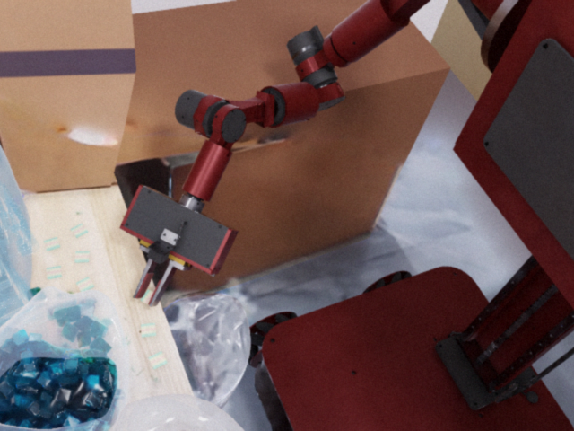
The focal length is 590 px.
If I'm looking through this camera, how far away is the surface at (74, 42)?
It's 0.868 m away.
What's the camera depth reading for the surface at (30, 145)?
Somewhere near 0.953 m.
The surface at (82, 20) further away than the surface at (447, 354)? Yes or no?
no
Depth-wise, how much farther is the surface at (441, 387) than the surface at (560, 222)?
Roughly 0.689 m.
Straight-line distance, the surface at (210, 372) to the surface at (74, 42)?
About 0.840 m.
